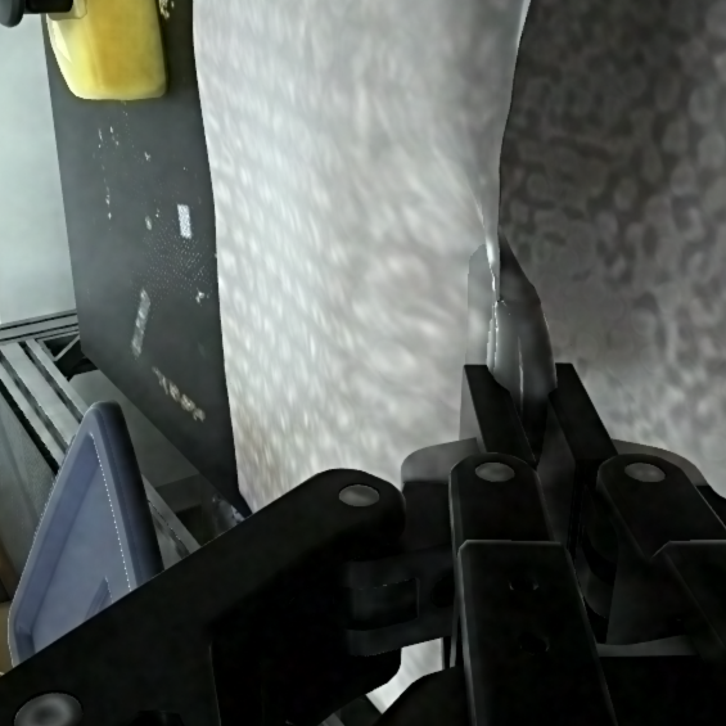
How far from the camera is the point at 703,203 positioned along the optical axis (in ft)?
0.852

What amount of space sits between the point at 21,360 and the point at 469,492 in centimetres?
81.7

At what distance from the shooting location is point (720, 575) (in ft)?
0.317

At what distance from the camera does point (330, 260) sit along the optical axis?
0.199 meters

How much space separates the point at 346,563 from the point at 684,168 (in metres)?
0.190

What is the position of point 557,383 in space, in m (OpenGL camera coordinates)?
(0.032, -0.003, -0.156)

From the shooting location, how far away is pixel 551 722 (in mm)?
78

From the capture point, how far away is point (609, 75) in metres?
0.274

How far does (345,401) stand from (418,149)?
0.229 feet

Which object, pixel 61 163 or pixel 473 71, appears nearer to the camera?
pixel 473 71

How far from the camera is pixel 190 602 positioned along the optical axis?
9.9cm

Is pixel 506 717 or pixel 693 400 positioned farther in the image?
pixel 693 400

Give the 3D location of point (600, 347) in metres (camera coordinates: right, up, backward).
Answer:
(0.077, 0.005, -0.303)

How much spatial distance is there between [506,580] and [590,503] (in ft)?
0.128

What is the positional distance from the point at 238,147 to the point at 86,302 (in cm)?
57.8

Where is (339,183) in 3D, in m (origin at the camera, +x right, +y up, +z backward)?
(-0.005, 0.036, -0.185)

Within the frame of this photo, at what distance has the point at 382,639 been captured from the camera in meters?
0.122

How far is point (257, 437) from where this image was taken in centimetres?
28.2

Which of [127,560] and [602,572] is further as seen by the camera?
[127,560]

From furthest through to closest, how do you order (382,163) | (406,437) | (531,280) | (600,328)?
(531,280), (600,328), (406,437), (382,163)

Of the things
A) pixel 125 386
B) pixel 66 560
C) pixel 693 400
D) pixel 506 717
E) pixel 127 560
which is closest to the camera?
pixel 506 717

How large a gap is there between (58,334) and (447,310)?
807mm

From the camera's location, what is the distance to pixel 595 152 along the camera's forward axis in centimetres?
28.6
